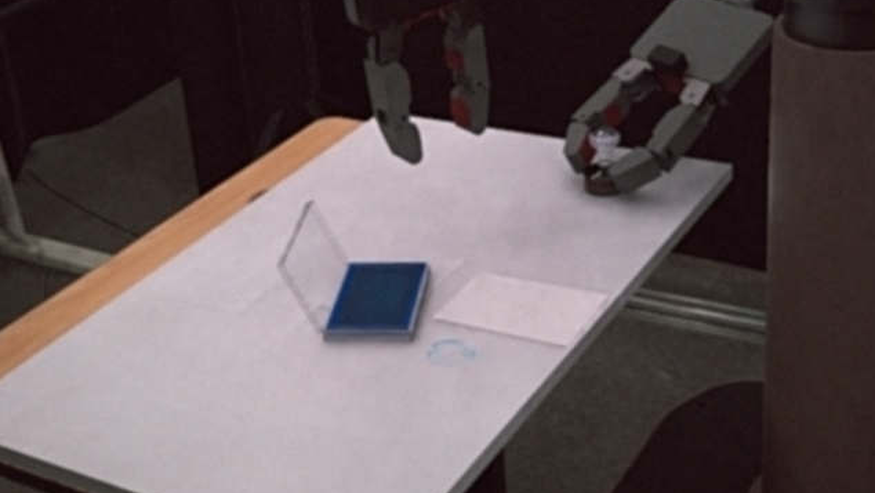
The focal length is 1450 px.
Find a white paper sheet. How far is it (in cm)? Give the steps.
Position in the image: (508, 305)
Endpoints: (453, 296), (587, 321)
Span in pixels = sqrt((587 - 453)^2 + (321 - 296)^2) = 136 px
True span: about 14.5 cm
Distance from the camera = focal length * true span / span in pixels = 1450 * 14.5 / 136 = 154.6 cm
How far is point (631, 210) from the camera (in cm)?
163.0
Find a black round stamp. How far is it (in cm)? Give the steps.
Position in the image: (601, 170)
Endpoints: (599, 188), (602, 128)
Span in pixels = sqrt((602 - 599)^2 + (188 - 128)^2) = 60 px
True span: about 6.9 cm
Distance from the camera = focal length * true span / span in pixels = 1450 * 6.9 / 60 = 166.8 cm
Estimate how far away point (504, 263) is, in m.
1.55
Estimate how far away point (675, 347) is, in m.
2.47
